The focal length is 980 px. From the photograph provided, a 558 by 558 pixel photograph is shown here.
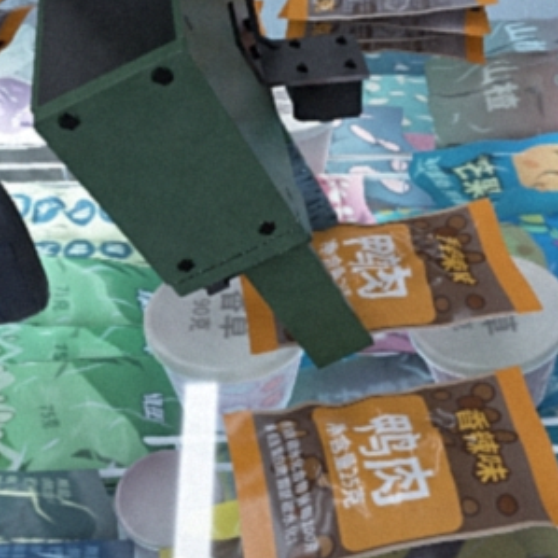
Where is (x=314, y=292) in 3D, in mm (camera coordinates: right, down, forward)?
(13, 5, 346)

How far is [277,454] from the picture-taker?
1.157 feet

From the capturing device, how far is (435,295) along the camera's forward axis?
38.6 cm

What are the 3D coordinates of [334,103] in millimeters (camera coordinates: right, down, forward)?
(19, -59, 331)

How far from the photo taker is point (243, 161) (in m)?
0.261

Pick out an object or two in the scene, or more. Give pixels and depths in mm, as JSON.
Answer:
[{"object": "snack packet", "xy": [439, 452], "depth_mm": 338}]

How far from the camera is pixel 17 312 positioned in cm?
38.8

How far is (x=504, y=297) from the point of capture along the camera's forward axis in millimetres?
386

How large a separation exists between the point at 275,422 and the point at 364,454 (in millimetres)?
40

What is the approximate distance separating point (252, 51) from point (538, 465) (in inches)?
6.86

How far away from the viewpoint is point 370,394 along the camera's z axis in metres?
0.369

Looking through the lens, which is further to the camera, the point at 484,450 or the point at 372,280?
the point at 372,280

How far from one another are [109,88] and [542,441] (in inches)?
7.94

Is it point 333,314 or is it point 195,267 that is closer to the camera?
point 195,267

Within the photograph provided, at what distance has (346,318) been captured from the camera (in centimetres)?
35.8

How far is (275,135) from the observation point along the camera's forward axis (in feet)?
0.999

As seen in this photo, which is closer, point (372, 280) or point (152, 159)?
point (152, 159)

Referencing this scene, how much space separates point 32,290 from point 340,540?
15.4 cm
